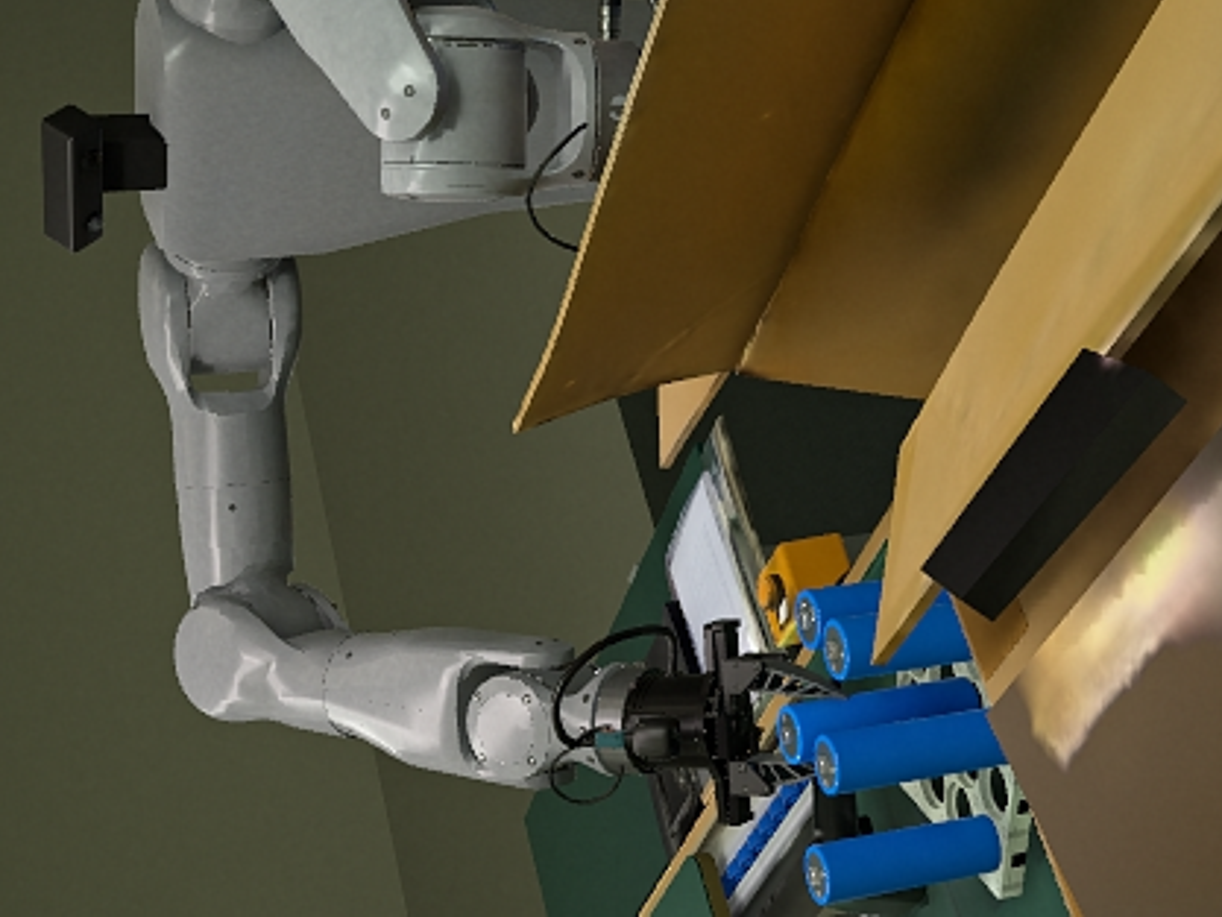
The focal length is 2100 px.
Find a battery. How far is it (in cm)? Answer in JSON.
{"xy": [880, 766], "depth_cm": 137.0}
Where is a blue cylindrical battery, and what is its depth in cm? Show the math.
Location: (948, 854)
Edge pixels: (806, 877), (999, 841)
Size in the image = √((999 − 806)² + (877 − 841)²) = 196 px
Real size ≈ 13.8 cm
Distance from the camera = focal length × real size ÷ size in the image = 2100 × 13.8 ÷ 196 = 147.9 cm
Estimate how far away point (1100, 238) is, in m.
0.810
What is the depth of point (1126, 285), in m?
0.765
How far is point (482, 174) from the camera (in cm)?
108.3
